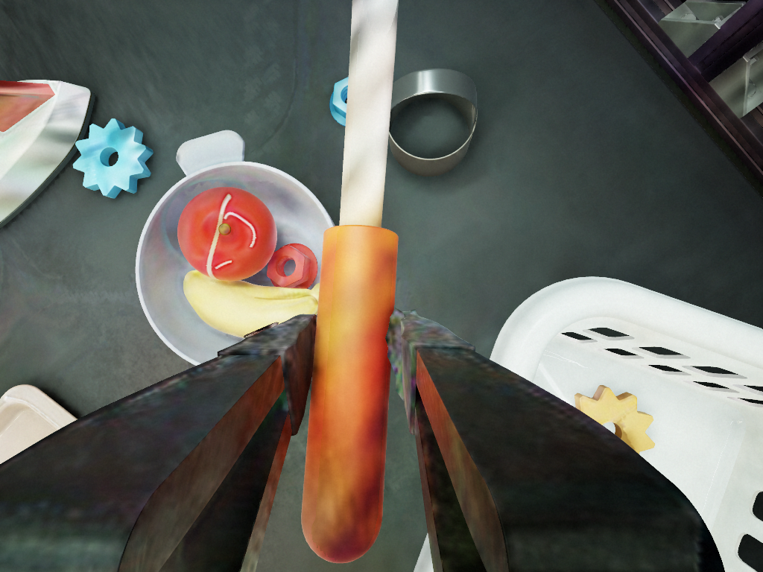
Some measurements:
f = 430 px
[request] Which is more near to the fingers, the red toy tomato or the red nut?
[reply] red toy tomato
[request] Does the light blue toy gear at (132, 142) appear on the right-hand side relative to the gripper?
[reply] no
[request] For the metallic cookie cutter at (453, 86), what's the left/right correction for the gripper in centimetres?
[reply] 4.4 to the right
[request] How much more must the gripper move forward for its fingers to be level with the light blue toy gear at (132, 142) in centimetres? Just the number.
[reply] 21.3
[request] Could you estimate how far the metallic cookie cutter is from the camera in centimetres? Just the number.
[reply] 21.8
